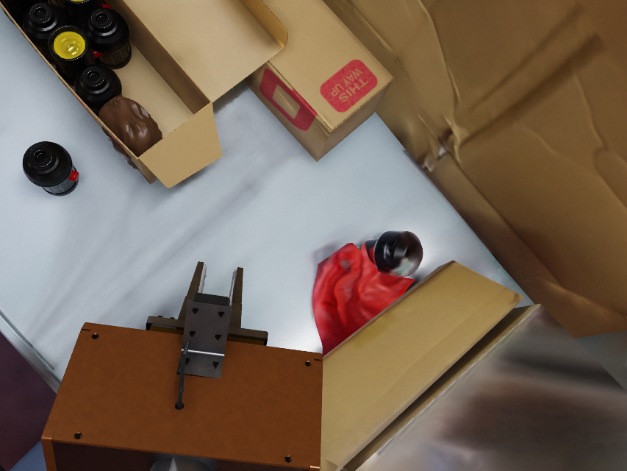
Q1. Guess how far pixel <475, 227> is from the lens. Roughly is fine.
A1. Around 66 cm.

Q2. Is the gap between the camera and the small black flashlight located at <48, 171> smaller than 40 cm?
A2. nope

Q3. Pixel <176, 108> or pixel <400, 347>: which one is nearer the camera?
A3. Pixel <400, 347>.

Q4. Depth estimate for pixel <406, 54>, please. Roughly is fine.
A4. Somewhere near 59 cm.

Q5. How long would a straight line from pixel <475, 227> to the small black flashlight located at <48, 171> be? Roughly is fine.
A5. Roughly 40 cm in a straight line.

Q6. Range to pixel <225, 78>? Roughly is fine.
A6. The depth is 57 cm.

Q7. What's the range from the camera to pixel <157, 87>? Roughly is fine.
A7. About 65 cm from the camera.

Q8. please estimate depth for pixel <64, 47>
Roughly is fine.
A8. Maybe 59 cm.

